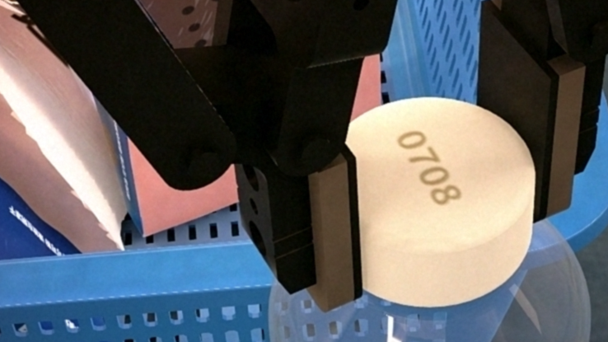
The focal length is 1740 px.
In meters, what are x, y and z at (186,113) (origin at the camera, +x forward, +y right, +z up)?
(0.245, -0.017, 0.008)

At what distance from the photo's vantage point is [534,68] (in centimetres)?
28.4

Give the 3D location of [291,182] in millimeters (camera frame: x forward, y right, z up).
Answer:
(273, -2, -2)

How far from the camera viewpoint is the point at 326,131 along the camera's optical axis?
10.28 inches

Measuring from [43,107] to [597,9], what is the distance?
31.4 centimetres

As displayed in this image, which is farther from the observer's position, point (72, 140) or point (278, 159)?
point (72, 140)

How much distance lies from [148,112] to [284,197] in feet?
0.131

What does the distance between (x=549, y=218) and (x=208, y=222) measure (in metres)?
0.176

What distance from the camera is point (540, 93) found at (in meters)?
0.285

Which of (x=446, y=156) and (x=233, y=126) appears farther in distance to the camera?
(x=446, y=156)

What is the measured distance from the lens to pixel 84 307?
451mm

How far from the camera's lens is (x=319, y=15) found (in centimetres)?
23.8

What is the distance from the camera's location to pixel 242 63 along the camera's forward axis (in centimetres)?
26.4

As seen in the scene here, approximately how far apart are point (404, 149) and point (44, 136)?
0.842 ft

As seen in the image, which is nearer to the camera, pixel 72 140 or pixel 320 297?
pixel 320 297

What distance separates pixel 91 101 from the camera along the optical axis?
0.581 m

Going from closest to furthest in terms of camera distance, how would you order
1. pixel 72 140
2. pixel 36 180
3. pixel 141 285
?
pixel 141 285
pixel 36 180
pixel 72 140

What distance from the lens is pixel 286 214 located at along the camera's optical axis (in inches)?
10.93

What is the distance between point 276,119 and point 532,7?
0.051m

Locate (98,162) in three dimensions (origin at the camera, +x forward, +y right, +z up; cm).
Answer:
(58.8, -6.9, 0.3)

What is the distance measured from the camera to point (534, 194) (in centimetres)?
29.4

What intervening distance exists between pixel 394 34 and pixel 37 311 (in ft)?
0.861

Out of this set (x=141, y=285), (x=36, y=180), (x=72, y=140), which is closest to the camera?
(x=141, y=285)
